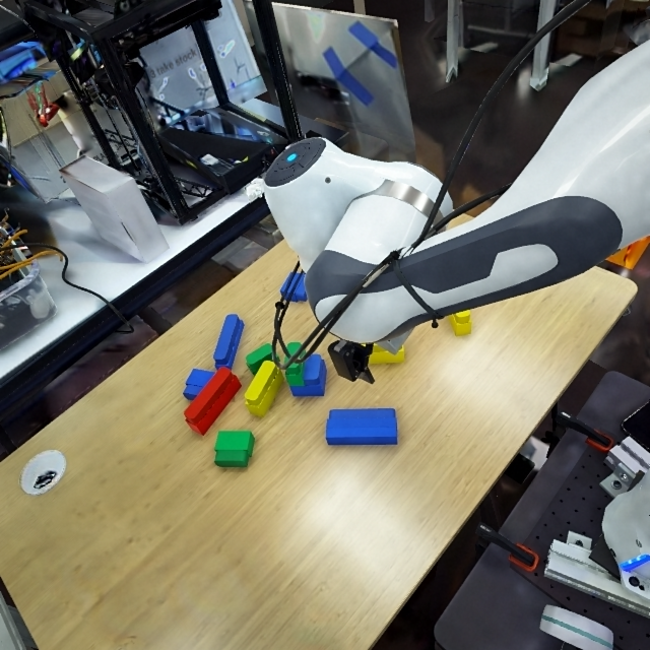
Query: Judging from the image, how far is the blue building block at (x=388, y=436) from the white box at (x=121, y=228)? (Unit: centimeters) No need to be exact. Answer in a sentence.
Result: distance from the blue building block at (x=388, y=436) to the white box at (x=121, y=228) is roughly 78 cm
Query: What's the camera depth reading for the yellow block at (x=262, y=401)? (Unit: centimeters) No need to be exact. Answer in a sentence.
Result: The z-distance from the camera to the yellow block at (x=262, y=401) is 98 cm.
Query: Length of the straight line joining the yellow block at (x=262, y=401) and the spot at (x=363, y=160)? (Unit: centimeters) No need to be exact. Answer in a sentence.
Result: The straight-line distance between the yellow block at (x=262, y=401) and the spot at (x=363, y=160) is 61 cm.
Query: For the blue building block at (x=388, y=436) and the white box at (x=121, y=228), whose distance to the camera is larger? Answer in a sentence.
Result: Of the two, the blue building block at (x=388, y=436) and the white box at (x=121, y=228), the farther is the white box.
